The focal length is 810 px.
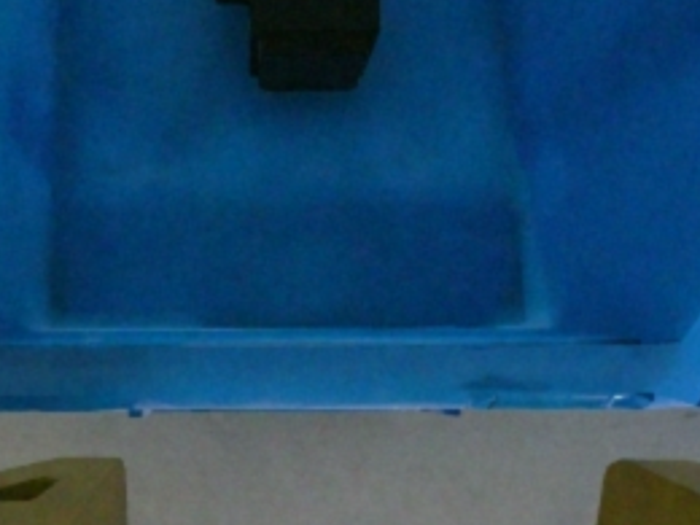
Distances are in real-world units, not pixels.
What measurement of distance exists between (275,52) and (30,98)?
0.061 m

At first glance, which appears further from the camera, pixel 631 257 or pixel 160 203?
pixel 160 203

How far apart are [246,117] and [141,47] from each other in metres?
0.036

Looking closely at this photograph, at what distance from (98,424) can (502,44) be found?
5.94 inches

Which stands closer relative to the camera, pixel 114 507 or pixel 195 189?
pixel 114 507

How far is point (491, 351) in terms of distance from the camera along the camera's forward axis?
0.481ft

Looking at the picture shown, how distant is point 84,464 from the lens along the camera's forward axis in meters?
0.063

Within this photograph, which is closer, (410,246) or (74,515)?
(74,515)

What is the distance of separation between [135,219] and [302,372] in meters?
0.087

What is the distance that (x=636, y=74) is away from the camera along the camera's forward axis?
0.528 feet

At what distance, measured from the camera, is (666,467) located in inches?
2.67

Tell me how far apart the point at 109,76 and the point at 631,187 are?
136mm

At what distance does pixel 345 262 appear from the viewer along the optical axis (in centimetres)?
21.8

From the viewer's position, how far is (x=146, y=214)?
21.3 cm

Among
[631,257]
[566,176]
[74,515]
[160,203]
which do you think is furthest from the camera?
[160,203]

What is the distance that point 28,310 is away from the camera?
189 mm

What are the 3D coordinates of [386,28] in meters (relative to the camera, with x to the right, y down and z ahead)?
(0.010, -0.066, 0.229)

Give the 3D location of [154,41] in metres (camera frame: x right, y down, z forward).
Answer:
(-0.055, -0.062, 0.220)

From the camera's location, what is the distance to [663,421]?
0.226 metres

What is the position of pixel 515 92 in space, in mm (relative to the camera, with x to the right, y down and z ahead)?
(44, -46, 225)

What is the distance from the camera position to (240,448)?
212mm

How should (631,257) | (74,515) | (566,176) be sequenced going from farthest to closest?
(566,176), (631,257), (74,515)

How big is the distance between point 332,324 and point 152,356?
0.080m
